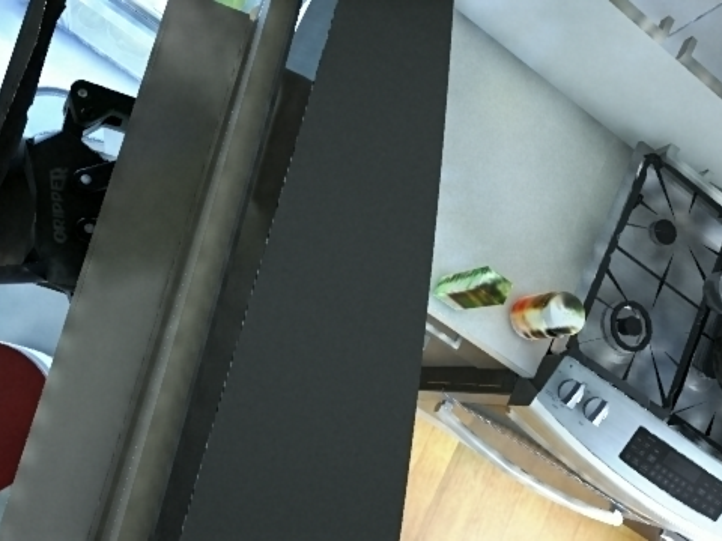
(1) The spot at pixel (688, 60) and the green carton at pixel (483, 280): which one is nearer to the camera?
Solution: the spot at pixel (688, 60)
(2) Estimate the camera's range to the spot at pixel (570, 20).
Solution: 127.6 cm
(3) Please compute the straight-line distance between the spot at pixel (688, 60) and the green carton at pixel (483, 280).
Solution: 45.3 cm
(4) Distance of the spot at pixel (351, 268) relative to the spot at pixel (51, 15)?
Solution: 14.1 cm
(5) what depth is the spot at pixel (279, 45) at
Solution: 28.4 cm
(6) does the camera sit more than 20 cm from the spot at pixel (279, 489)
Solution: yes
